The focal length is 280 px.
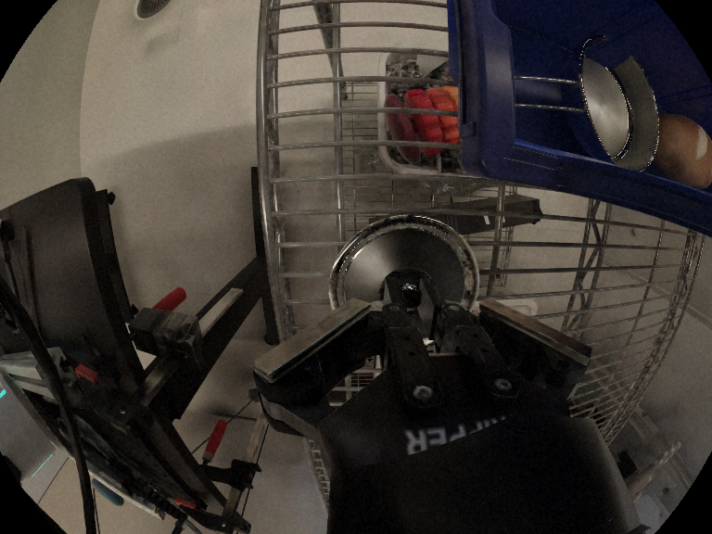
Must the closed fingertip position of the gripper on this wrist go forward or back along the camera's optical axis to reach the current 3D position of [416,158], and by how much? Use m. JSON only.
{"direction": "forward", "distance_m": 0.320}

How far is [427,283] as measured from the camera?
15.9 cm

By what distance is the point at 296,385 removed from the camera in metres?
0.077

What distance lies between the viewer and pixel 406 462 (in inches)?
1.62

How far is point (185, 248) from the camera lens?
35.80 inches

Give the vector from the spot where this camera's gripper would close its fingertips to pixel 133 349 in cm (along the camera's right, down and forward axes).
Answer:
(-22.2, 5.4, 0.3)

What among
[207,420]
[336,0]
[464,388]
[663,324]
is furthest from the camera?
[207,420]

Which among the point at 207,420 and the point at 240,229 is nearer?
the point at 240,229

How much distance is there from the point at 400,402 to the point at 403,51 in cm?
17.5

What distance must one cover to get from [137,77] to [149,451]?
124.0 cm

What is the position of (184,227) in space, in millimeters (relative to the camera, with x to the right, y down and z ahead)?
(-634, -146, 881)

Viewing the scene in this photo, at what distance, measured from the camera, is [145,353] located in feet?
3.615

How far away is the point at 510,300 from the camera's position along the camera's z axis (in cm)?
64.0

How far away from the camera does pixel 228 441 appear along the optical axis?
107.8cm

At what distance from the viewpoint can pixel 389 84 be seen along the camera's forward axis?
54.2 cm

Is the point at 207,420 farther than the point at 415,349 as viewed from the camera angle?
Yes

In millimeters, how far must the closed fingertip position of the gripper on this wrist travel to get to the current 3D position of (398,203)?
726

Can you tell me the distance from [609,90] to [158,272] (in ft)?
4.316

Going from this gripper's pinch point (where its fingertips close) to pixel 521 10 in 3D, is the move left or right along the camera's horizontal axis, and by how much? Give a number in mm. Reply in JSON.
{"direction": "right", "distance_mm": 68}

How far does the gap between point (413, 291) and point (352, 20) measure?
0.942 meters

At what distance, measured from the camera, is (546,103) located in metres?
0.128

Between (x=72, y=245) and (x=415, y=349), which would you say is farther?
(x=72, y=245)

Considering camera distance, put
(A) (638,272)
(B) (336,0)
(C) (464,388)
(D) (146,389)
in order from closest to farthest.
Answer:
1. (C) (464,388)
2. (B) (336,0)
3. (D) (146,389)
4. (A) (638,272)

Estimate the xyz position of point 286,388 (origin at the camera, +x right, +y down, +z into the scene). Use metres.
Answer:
(-0.021, 0.037, 0.076)

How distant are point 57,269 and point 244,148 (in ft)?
2.524

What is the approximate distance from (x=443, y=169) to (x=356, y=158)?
1.085 feet

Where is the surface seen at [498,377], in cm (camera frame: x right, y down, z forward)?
(4.4, 3.4, 7.3)
